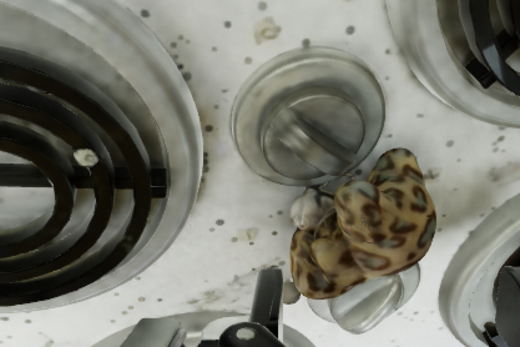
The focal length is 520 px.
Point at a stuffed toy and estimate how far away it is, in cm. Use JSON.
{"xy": [389, 245], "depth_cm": 16.3}
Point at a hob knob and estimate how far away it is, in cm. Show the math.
Position in the image: (326, 142)
Endpoints: (260, 132), (365, 132)
Span in pixels = 365 − 260 = 105 px
Real span ≈ 3.5 cm
Distance from the camera = focal length × real span / span in pixels = 520 × 3.5 / 105 = 17.3 cm
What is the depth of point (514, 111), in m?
0.181
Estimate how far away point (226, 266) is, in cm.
21.8
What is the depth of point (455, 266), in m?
0.242
